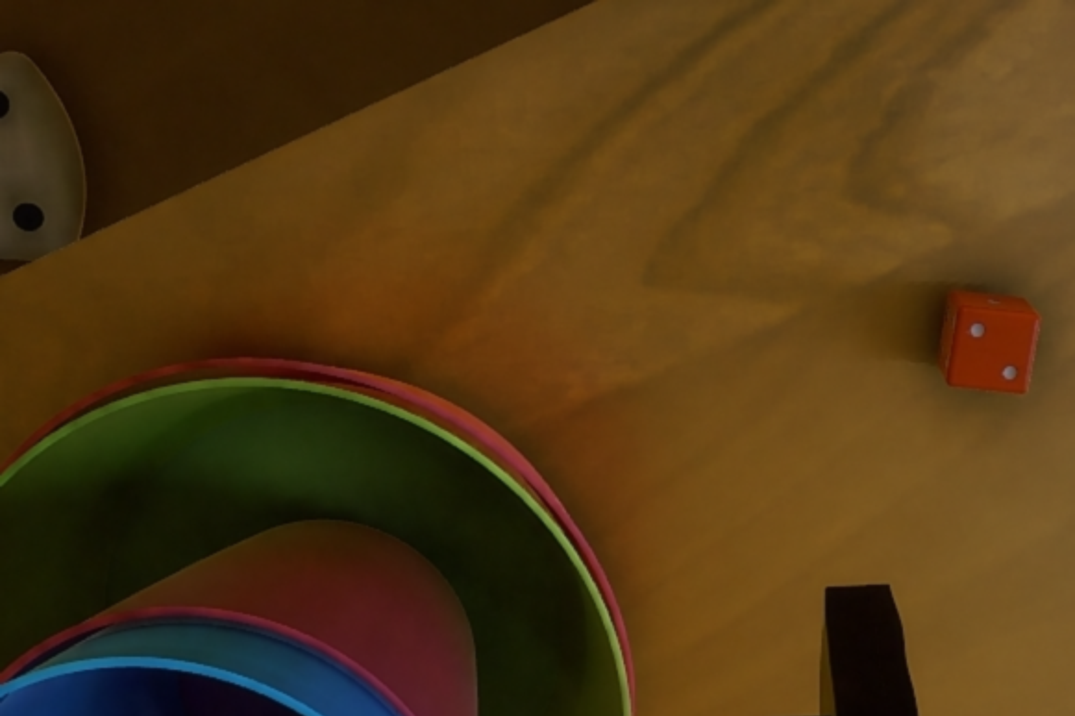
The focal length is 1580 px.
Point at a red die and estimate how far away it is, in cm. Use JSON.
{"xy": [990, 358], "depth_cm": 28.5}
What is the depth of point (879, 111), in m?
0.285
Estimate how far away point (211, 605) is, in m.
0.218
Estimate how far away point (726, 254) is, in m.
0.295
